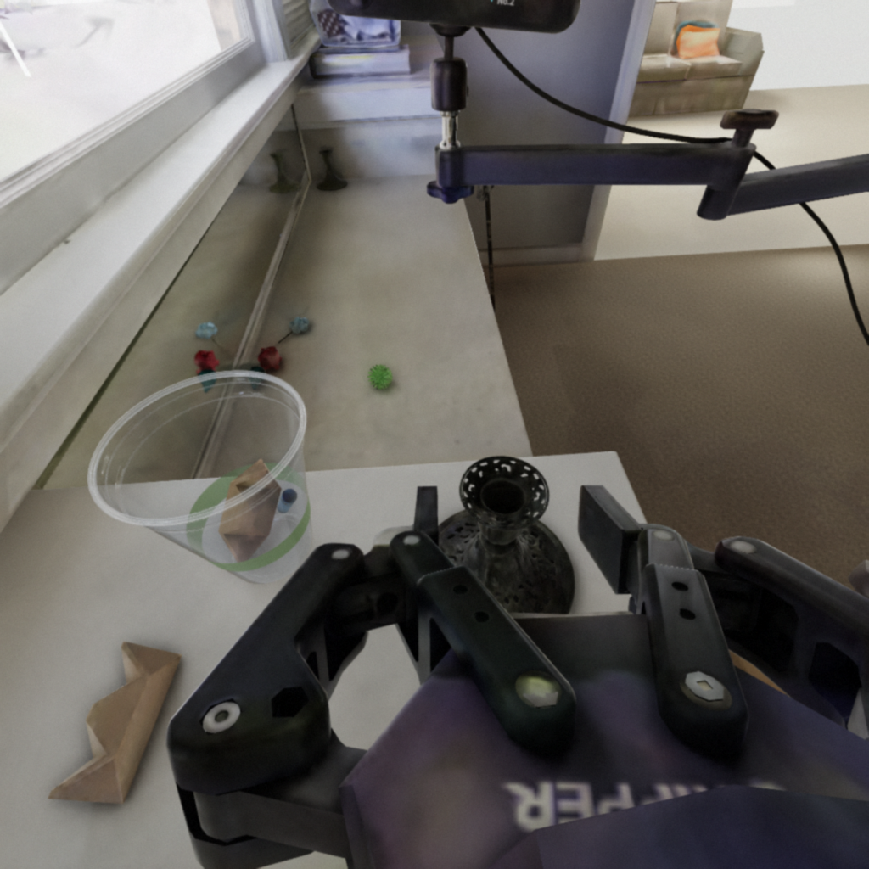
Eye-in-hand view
wrist frame vert delta from the gripper's centerline to the black pierced candlestick seen at (510, 557) (centimetres) = 5.5 down
the surface at (87, 345) distance from fingertips (centimetres) = 42.0
the black pierced candlestick seen at (510, 557) offset from the fingertips along pointing direction (centimetres) = 5.7
TCP lateral offset to the black pierced candlestick seen at (510, 557) (centimetres) = 1.5 right
the surface at (399, 4) lateral displacement relative to the gripper (centimetres) = 4.7 left
